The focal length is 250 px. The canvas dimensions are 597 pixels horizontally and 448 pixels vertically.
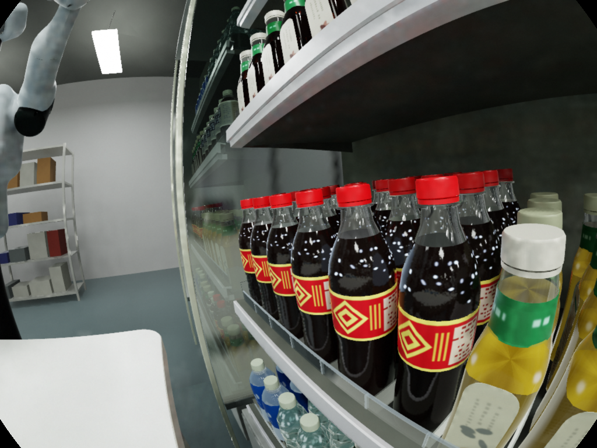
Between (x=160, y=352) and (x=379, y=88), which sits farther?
(x=379, y=88)

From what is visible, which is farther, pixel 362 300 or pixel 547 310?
pixel 362 300

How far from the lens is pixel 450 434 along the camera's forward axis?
10.4 centimetres

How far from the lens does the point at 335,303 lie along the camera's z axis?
0.21 metres

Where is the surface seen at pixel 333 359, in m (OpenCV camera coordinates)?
(0.043, 0.163, 0.264)

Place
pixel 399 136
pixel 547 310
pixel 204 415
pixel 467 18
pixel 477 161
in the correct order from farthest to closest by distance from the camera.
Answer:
pixel 204 415 → pixel 399 136 → pixel 477 161 → pixel 467 18 → pixel 547 310

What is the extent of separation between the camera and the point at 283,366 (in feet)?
0.95

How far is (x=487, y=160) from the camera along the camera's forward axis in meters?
0.34

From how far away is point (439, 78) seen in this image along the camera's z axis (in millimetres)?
215

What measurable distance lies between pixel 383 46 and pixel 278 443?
66.8cm

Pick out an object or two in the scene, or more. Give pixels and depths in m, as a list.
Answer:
- tea bottle (537, 257): 0.071 m
- cola bottle (352, 298): 0.191 m

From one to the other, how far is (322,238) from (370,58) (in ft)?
0.59

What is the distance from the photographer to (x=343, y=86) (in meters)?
0.24

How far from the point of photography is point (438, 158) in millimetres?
431

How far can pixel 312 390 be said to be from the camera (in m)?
0.23

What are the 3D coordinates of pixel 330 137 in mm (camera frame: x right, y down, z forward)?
(75, -200, 541)

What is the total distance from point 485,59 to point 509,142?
0.23m

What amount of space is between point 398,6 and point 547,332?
8.62 inches
